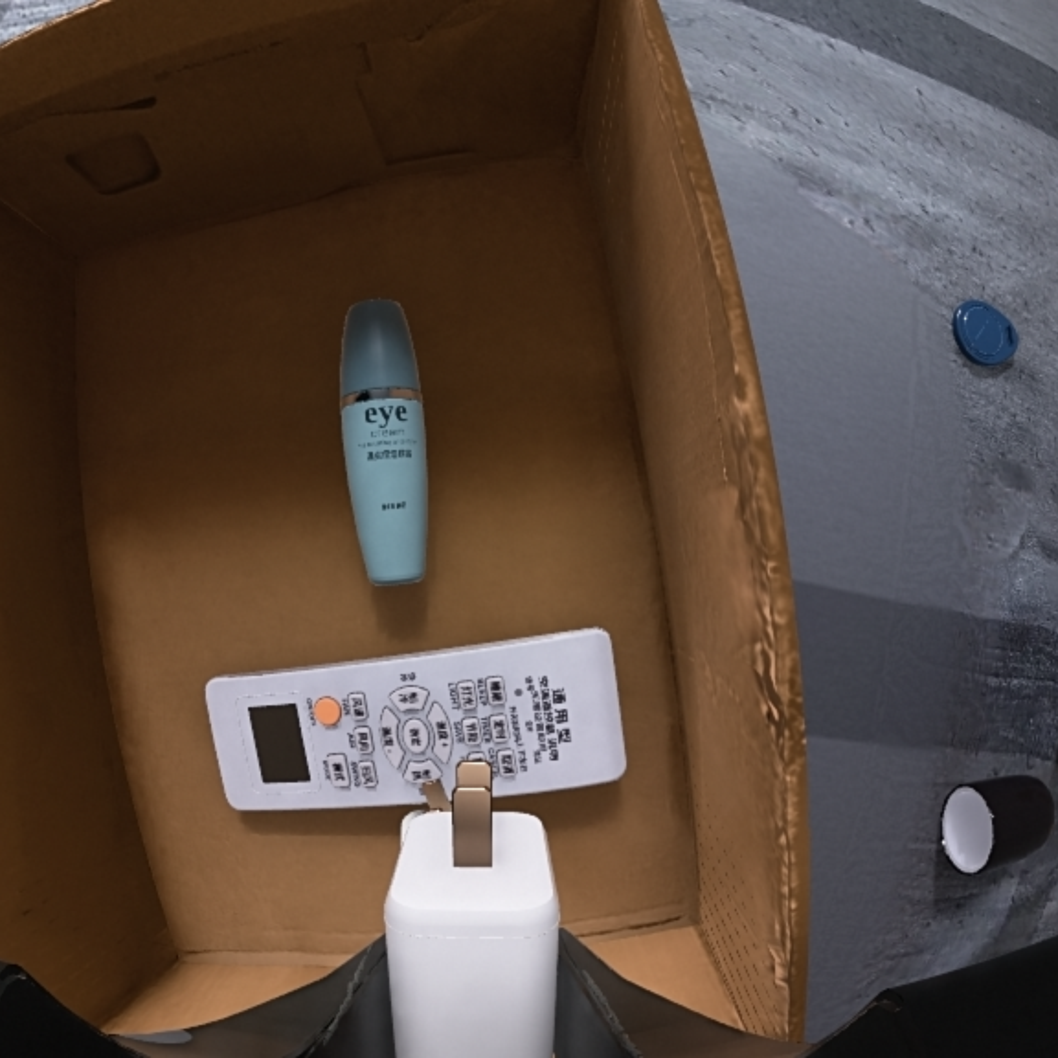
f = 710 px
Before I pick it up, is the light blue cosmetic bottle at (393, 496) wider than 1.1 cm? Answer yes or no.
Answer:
Yes
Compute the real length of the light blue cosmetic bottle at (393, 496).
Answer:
Roughly 5.8 cm
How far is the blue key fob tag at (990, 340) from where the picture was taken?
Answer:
Roughly 23.3 cm
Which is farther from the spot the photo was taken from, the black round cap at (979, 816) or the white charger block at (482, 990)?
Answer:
The black round cap
